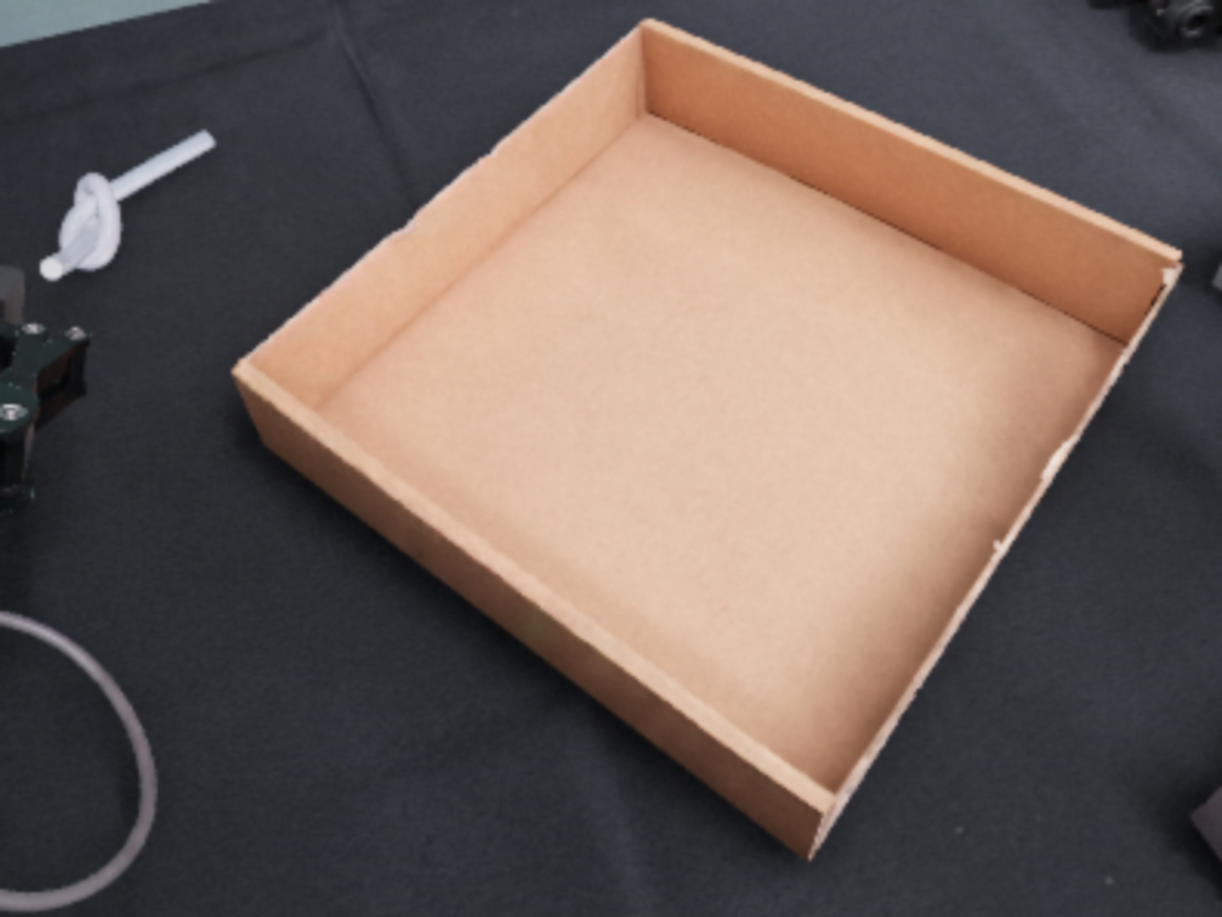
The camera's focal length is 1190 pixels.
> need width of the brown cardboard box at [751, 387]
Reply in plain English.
The real-world width of the brown cardboard box at [751, 387] is close to 20.7 cm.
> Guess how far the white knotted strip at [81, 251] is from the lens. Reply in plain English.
From where the picture was taken, the white knotted strip at [81, 251] is about 39.8 cm away.
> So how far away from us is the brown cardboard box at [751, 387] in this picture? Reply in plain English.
The image puts the brown cardboard box at [751, 387] at a depth of 37.7 cm.
